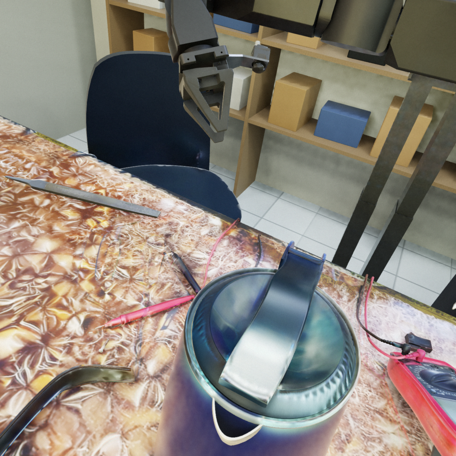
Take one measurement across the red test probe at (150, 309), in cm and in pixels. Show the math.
Real span ≈ 14.0 cm
Opposite edges: (96, 328), (194, 295)
Span in pixels = √((194 − 96)² + (328 − 295)²) = 103 px
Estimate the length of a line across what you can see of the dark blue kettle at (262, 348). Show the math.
Real span ≈ 12.6 cm
Opposite edges: (177, 348), (359, 348)
Span in pixels = 359 − 177 = 182 px
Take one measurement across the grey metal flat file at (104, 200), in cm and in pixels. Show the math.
Real span ≈ 32.0 cm
Opposite edges: (5, 176), (159, 214)
Span in pixels = √((159 − 5)² + (214 − 176)²) = 159 px
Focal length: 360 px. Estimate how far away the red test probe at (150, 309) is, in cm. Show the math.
Distance from the camera = focal length × real span ÷ span in pixels = 360 × 14.0 ÷ 103 = 48.9 cm
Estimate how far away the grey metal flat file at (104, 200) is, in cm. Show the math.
Distance from the camera = focal length × real span ÷ span in pixels = 360 × 32.0 ÷ 159 = 72.5 cm
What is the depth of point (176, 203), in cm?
70.8
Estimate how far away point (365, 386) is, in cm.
45.7
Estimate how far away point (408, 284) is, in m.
2.085
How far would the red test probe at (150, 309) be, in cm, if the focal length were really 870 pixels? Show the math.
Distance from the camera = focal length × real span ÷ span in pixels = 870 × 14.0 ÷ 103 = 118.3 cm
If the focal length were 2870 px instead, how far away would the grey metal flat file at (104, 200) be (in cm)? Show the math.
Distance from the camera = focal length × real span ÷ span in pixels = 2870 × 32.0 ÷ 159 = 577.6 cm
